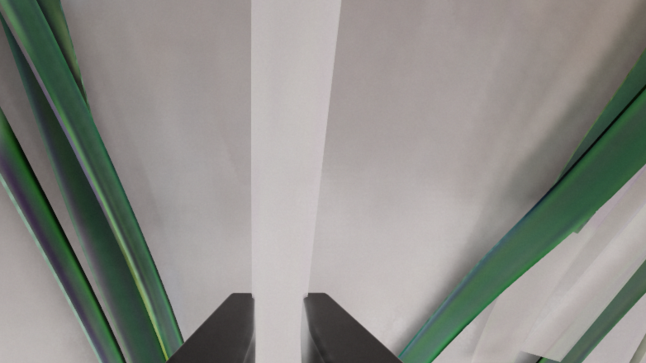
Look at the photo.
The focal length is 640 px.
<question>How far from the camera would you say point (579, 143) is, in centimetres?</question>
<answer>About 10.5 cm.</answer>
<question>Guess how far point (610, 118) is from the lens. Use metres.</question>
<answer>Approximately 0.101 m.</answer>
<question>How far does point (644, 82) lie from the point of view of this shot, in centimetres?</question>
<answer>Depth: 9.7 cm.</answer>
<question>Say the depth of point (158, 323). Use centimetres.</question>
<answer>Looks like 12.0 cm.</answer>
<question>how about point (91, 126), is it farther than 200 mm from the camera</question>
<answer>nope</answer>
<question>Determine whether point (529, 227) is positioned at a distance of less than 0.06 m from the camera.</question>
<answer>nope</answer>
